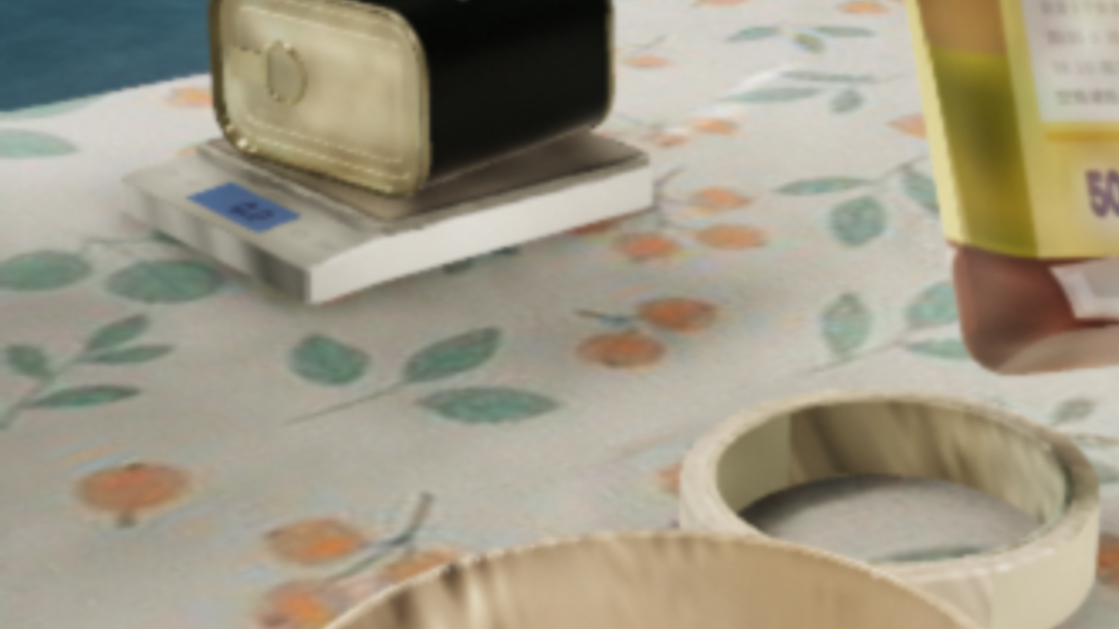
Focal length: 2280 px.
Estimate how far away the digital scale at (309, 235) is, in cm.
68.2
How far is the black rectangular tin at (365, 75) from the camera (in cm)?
70.1
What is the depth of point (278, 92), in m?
0.69
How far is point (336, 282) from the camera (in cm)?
63.8
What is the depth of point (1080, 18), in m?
0.48
